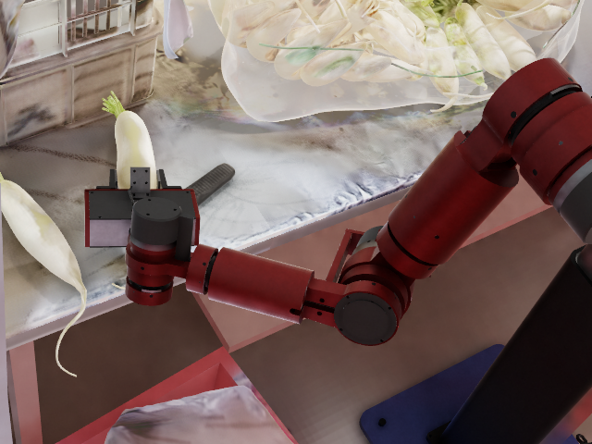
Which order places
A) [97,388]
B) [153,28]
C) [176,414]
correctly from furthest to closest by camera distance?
1. [97,388]
2. [176,414]
3. [153,28]

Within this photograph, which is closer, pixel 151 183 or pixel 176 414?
pixel 151 183

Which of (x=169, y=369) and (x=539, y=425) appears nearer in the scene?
(x=539, y=425)

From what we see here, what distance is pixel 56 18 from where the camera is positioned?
4.506 ft

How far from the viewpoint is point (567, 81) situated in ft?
3.328

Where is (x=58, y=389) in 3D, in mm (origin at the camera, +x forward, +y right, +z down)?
(2172, -503, 356)

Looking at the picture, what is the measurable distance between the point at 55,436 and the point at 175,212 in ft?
3.596

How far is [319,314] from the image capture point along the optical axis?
3.887ft

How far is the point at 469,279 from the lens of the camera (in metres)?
2.509

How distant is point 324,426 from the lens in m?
2.226

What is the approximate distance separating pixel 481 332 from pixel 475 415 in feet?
1.379

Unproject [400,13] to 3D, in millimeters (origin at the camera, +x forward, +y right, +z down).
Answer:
(1739, 178, -354)

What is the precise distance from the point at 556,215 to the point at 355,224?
2.093 ft

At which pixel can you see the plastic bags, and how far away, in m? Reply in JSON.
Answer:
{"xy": [179, 14], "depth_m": 1.371}

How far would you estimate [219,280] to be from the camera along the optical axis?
1.171 meters

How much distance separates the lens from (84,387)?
218.5 cm

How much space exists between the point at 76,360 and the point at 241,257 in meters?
1.144

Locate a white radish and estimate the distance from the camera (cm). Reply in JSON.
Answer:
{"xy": [30, 225], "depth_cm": 139.5}

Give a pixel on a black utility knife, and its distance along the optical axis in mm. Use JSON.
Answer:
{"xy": [202, 187], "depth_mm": 1521}

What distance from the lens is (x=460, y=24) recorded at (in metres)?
1.781
